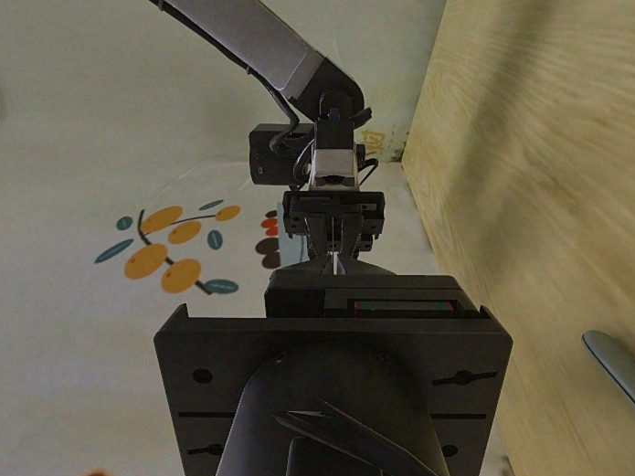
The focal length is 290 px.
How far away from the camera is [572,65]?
0.213 meters

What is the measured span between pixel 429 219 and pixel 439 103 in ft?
0.642

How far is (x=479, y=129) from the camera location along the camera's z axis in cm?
34.3

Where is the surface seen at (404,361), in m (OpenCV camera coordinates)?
(0.026, 0.035, 0.085)

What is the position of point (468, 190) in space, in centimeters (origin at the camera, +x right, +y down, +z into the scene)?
(19.4, -6.2, 36.0)

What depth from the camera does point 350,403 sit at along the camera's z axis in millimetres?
67

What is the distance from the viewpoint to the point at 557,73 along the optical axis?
0.745 feet

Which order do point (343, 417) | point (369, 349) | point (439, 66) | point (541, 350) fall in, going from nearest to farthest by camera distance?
1. point (343, 417)
2. point (369, 349)
3. point (541, 350)
4. point (439, 66)

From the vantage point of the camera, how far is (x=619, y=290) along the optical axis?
0.174 metres

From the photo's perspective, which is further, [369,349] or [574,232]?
[574,232]

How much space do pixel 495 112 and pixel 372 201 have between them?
0.181m

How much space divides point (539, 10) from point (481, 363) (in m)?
0.342

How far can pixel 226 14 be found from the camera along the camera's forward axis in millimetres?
264

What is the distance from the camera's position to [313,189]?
0.287 metres

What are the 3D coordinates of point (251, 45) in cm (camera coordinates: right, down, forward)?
(-6.1, -18.8, 27.7)

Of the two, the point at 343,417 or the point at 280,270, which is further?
the point at 280,270

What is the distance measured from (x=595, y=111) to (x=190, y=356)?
285mm

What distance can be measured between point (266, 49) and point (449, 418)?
1.031 feet

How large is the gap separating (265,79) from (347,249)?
7.94 inches

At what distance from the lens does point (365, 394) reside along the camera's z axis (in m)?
0.069

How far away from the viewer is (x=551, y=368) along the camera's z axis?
0.222 m

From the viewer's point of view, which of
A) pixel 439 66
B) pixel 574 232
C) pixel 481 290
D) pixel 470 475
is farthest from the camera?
pixel 439 66
